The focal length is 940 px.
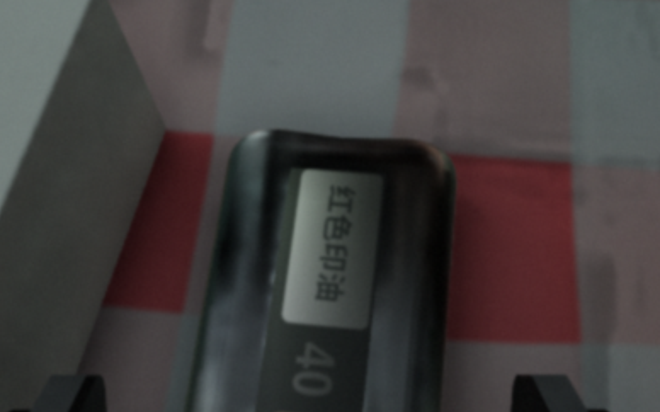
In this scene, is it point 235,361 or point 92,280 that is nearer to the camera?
point 235,361

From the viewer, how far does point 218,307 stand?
16.7cm

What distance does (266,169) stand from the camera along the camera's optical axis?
176 mm

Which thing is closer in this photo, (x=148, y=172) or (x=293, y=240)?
(x=293, y=240)

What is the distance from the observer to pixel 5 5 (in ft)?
0.518

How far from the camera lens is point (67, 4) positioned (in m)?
0.157

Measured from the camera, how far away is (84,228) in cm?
17.6

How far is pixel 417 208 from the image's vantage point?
0.171 metres

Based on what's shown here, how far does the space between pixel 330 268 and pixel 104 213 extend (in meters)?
0.049

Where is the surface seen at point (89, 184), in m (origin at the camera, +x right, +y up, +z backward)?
(-0.045, 0.004, -0.174)

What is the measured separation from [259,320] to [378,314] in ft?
0.069

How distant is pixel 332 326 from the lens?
16.3 cm

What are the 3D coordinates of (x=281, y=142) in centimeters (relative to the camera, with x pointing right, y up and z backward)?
(-0.9, 1.2, -17.9)

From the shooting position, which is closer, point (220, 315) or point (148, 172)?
point (220, 315)

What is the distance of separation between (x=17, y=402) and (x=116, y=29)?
6.9cm

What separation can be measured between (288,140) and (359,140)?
1.4 centimetres

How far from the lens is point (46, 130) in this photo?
6.00 inches
